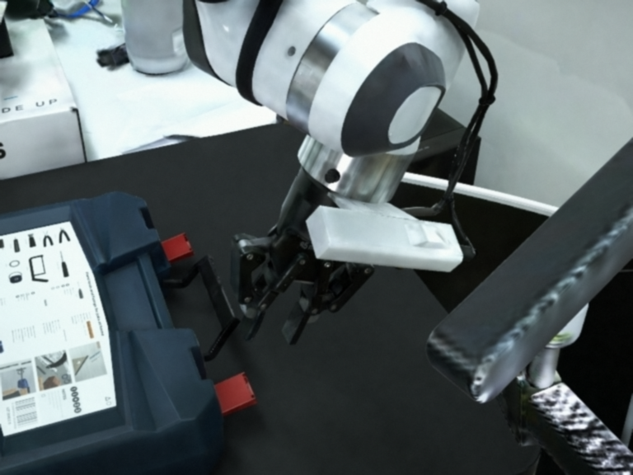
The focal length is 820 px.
Camera distance of the point at column 239, row 143?
1: 2511 mm 2: 1229 mm 3: 1756 mm
2
What's the z-distance of the point at column 448, row 121 from the camera?
1: 1805 mm 2: 1158 mm
1
Find the depth of the point at column 235, row 42.
1: 549 mm 2: 328 mm
1
How far would I have to move to get from the point at column 102, row 412 to the point at column 62, row 227 in a straight line?
1: 284 mm 2: 622 mm
1
how far away is the point at column 175, row 171 from the point at column 386, row 88
1: 693 mm 2: 1031 mm
1
